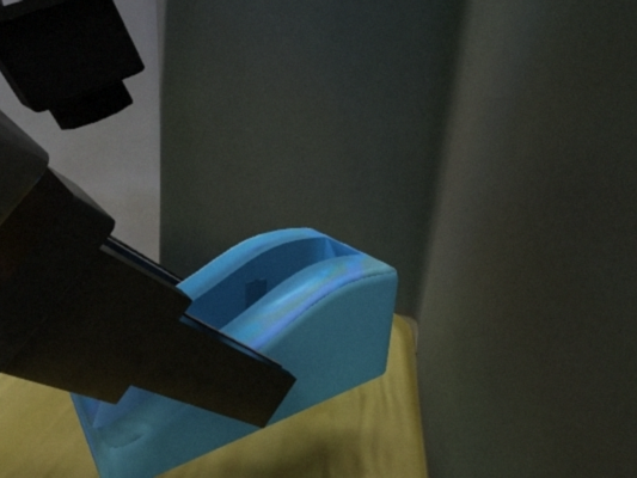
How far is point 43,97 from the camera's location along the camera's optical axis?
3.43 inches

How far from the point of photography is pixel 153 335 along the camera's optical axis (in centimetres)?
8.8

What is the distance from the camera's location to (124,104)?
10.1 centimetres

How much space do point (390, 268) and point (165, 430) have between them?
0.081m

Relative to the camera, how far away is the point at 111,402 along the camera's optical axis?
87mm

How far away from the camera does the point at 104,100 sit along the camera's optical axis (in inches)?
3.82

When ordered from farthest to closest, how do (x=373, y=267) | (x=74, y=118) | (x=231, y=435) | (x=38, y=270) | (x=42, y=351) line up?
(x=373, y=267)
(x=231, y=435)
(x=74, y=118)
(x=42, y=351)
(x=38, y=270)

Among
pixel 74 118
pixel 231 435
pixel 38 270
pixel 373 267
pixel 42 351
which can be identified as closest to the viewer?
pixel 38 270

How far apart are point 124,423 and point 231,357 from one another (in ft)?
0.107

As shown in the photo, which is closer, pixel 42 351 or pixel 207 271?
pixel 42 351

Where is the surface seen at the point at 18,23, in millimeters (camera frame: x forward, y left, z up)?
(82, 54, 39)

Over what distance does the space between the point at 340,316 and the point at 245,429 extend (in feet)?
0.135

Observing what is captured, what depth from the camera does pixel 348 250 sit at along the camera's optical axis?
0.163 meters

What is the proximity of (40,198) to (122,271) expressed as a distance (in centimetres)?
2.1

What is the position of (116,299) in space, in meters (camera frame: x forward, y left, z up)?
(0.081, 0.036, -0.011)

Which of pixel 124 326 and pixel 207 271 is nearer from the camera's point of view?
pixel 124 326

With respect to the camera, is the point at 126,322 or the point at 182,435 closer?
the point at 126,322

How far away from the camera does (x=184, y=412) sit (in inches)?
4.39

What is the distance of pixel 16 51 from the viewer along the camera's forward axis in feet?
0.271

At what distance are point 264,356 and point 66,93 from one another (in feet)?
0.246

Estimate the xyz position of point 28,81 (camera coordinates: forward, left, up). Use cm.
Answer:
(8.5, 5.4, 2.9)

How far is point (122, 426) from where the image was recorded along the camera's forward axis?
109 millimetres
